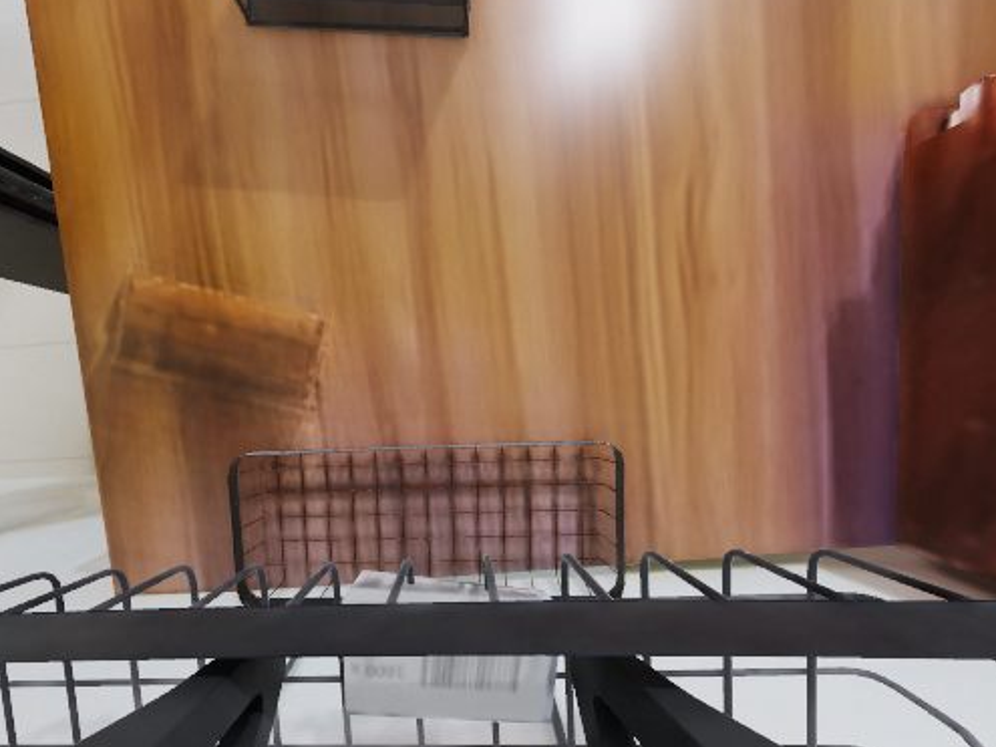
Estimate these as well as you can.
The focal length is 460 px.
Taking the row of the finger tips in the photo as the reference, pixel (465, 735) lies below it.
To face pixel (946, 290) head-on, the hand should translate 35.8 cm to the right and 7.5 cm up.
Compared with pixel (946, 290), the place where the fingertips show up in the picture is lower.
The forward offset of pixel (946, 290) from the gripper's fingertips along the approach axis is 23.8 cm.
